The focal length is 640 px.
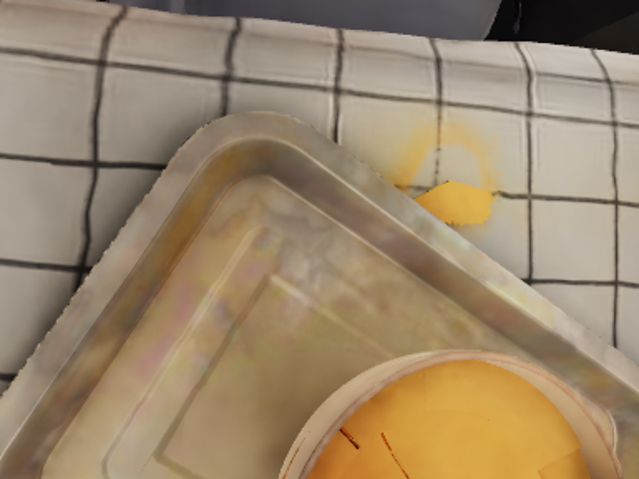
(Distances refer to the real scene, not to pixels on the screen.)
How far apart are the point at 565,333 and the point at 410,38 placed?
5.78 inches

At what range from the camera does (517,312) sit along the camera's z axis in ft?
0.900

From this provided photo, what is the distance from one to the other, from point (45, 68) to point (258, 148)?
0.275ft

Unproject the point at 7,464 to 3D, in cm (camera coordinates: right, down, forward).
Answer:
(-10.1, 7.2, 21.3)

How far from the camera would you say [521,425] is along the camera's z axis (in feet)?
0.722

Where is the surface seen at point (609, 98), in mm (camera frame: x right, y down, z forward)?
(143, -70, 313)

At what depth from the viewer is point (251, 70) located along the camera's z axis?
10.08 inches

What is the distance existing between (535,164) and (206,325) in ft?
0.545

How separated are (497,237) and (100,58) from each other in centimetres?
18.5

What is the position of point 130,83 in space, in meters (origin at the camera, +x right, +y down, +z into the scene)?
(-0.073, -0.060, 0.240)

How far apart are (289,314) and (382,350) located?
43 mm

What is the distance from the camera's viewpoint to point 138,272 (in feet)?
0.742

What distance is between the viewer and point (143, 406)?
0.239 metres

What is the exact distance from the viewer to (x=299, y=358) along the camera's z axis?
0.258 metres

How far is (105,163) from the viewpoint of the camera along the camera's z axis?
23.8cm

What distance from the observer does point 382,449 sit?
0.677 ft

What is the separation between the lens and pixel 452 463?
21.1cm

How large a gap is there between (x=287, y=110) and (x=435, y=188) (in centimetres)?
7.3

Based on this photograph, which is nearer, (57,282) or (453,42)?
(57,282)
